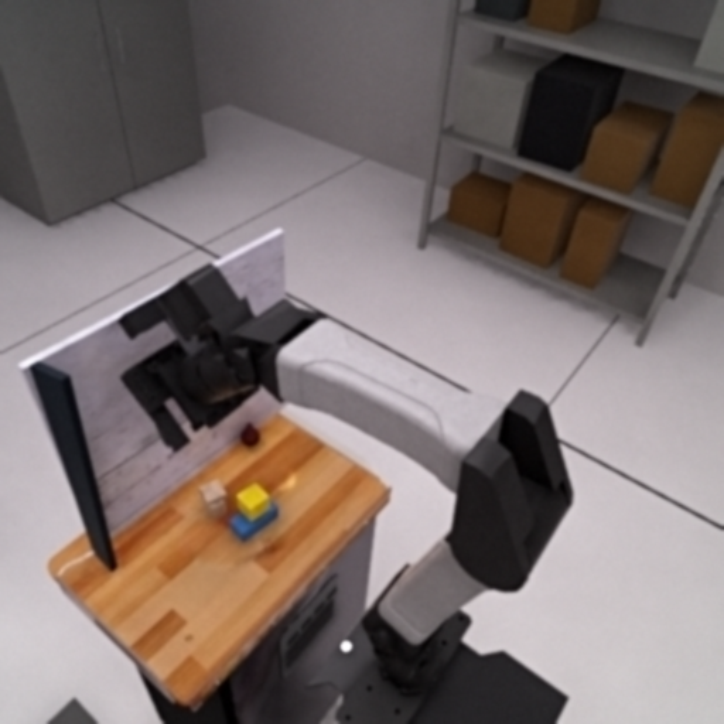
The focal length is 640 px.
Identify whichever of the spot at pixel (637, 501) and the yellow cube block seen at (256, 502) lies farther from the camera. spot at pixel (637, 501)
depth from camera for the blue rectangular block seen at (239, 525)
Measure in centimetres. 88.7
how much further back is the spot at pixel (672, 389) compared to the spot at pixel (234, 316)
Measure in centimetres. 168.4
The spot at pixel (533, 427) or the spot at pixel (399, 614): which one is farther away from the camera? spot at pixel (399, 614)
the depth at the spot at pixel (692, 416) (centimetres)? 218.0
